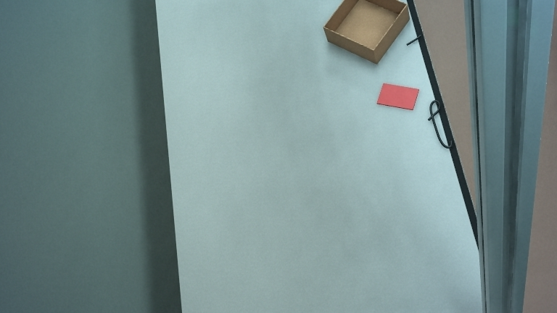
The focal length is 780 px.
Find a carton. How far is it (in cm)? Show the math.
Position in the image: (370, 17)
Edges: (340, 3), (393, 41)
Apparent span = √((393 - 340)² + (41 - 3)²) = 65 px
Real span ≈ 18.6 cm
Depth = focal length × real span / apparent span = 780 × 18.6 / 65 = 223.2 cm
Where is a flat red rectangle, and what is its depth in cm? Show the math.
Position in the image: (389, 90)
Edges: (380, 93), (416, 99)
Apparent span = √((416 - 380)² + (99 - 93)²) = 36 px
Real span ≈ 9.9 cm
Depth = focal length × real span / apparent span = 780 × 9.9 / 36 = 214.5 cm
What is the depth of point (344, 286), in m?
1.895
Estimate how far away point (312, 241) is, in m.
1.968
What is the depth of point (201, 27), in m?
2.366
